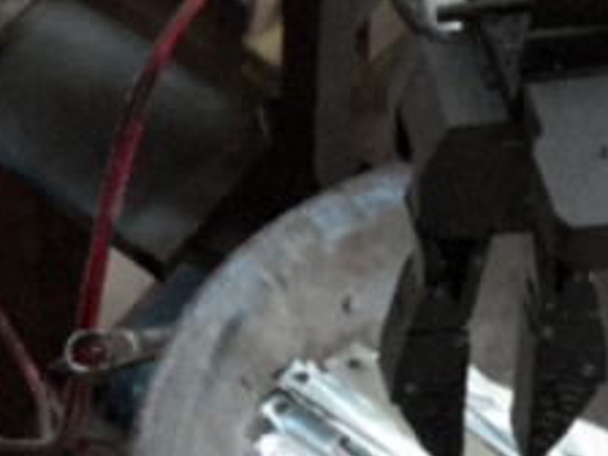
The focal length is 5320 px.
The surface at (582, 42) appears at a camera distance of 1.87 metres.
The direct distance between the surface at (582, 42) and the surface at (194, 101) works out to 0.44 metres.
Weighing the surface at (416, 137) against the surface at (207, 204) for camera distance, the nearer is the surface at (416, 137).
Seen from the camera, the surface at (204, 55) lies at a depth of 2.28 metres.
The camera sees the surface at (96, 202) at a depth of 2.25 metres.
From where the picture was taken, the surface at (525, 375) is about 2.02 metres away.
